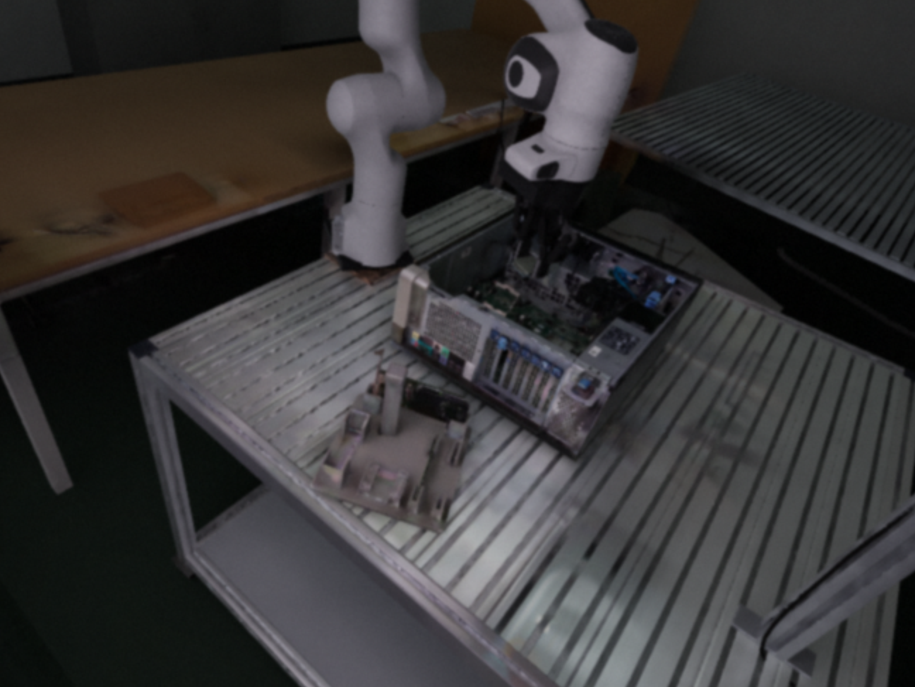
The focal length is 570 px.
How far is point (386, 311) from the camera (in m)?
1.213
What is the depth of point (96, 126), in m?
1.918
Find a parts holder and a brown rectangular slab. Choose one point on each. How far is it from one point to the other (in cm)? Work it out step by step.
Parts holder: pixel (369, 441), depth ≈ 92.9 cm
Brown rectangular slab: pixel (167, 187), depth ≈ 165.4 cm
Offset across the image ≈ 88.6 cm
Depth offset = 165.4 − 92.9 = 72.5 cm
Total distance = √(offset across the image² + depth offset²) = √(88.6² + 72.5²) = 114.5 cm
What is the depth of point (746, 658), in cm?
74.3
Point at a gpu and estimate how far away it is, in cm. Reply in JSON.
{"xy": [446, 404], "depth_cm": 92.9}
